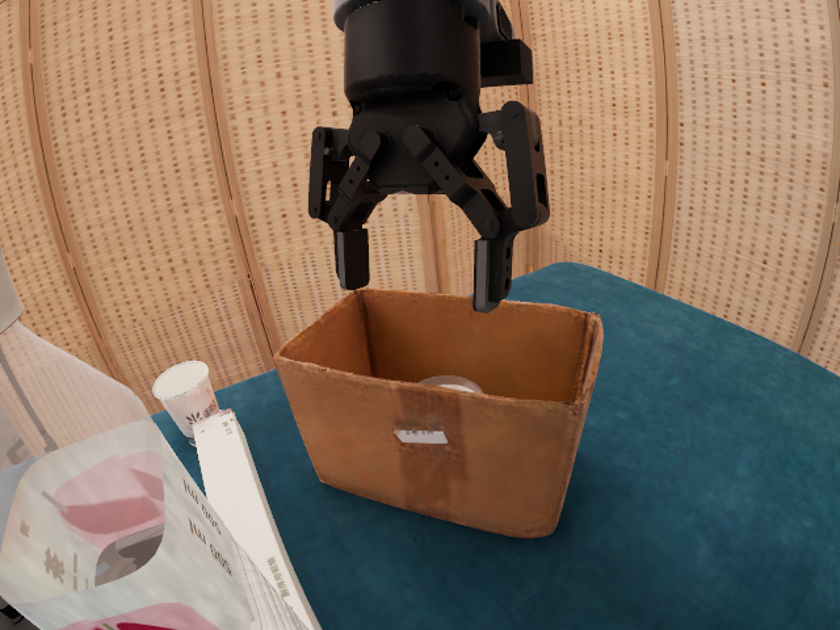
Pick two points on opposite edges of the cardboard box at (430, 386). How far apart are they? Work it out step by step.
Actual size ≈ 19.7 cm
Edge pixels: (404, 508), (450, 295)
Size in pixels = √((450 − 404)² + (508 − 295)²) = 218 px
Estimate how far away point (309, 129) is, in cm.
91.2
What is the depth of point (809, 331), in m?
0.641
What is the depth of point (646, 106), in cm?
88.4
